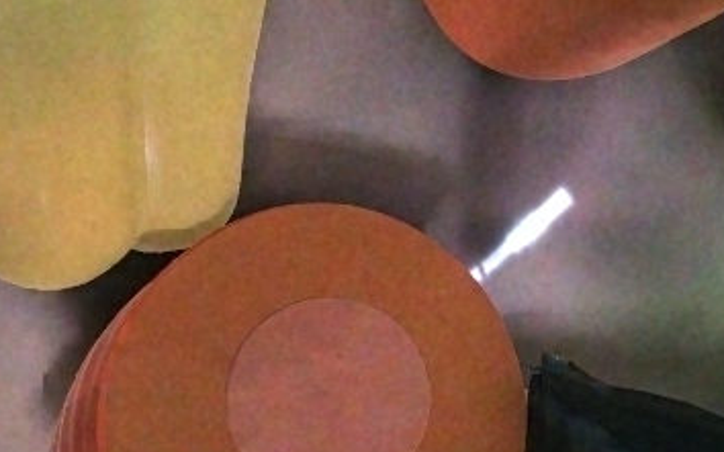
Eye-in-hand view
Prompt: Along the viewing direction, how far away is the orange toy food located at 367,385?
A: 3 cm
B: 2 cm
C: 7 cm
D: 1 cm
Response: C

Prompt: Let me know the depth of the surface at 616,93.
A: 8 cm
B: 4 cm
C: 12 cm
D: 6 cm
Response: A

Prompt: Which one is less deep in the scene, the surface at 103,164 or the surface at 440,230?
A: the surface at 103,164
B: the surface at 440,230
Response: A

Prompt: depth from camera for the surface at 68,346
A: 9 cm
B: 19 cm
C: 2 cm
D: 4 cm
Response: A

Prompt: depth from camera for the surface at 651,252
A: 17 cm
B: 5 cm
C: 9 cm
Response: C

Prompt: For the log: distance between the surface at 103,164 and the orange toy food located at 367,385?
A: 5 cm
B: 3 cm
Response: B

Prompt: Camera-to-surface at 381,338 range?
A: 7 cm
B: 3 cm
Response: A

